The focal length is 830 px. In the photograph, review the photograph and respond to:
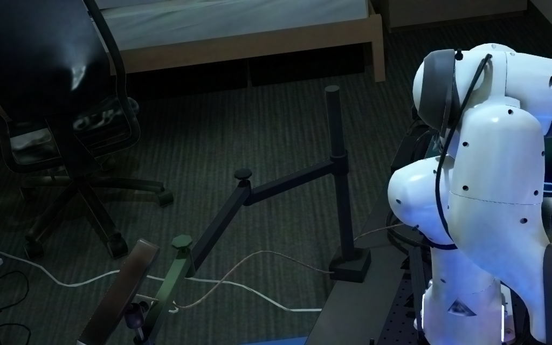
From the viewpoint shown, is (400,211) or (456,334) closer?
(400,211)

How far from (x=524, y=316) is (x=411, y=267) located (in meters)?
0.241

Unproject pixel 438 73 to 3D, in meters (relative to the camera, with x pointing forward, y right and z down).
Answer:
(1.042, 0.205, -0.125)

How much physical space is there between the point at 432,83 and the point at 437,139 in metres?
0.201

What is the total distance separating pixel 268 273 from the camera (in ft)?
10.147

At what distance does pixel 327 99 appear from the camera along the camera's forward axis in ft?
5.278

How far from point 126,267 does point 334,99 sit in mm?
619

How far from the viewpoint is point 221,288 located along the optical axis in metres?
3.053

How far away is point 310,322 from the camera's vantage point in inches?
111.51

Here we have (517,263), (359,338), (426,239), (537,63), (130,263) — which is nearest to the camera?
(517,263)

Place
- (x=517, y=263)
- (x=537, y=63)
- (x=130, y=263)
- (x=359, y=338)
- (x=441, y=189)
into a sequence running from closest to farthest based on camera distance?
(x=517, y=263)
(x=537, y=63)
(x=130, y=263)
(x=441, y=189)
(x=359, y=338)

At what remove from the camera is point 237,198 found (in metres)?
1.553

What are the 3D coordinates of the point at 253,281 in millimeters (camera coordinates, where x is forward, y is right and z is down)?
(3065, -85, 403)

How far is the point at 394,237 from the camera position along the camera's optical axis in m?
1.917

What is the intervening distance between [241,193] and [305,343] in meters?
0.340

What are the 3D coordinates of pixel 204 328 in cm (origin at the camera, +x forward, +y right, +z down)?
(287.4, -25.0, 54.3)

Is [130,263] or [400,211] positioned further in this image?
[400,211]

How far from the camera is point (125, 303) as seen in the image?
3.702 feet

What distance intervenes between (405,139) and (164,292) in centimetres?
110.5

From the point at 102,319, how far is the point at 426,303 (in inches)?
25.91

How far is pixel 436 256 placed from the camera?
1.430 m

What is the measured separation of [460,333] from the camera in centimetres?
148.1

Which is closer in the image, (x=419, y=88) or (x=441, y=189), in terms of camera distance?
(x=419, y=88)
